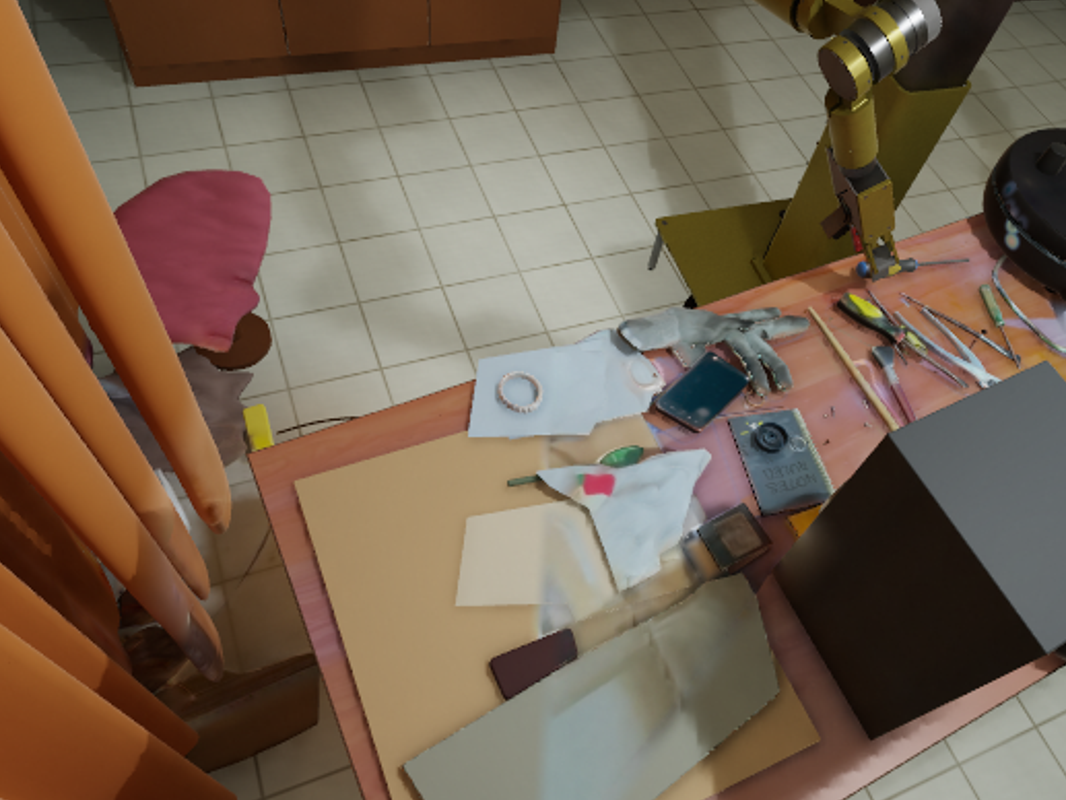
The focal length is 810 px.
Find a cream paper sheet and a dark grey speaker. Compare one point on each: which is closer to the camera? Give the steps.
Cream paper sheet: pixel (493, 551), depth ≈ 83.7 cm
Dark grey speaker: pixel (1021, 487), depth ≈ 63.6 cm
Comparison: 63.6 < 83.7
Answer: dark grey speaker
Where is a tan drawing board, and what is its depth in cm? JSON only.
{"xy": [421, 510], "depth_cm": 85.1}
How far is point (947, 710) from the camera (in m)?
0.832
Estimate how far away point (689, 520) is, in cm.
89.3
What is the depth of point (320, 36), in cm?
222.7
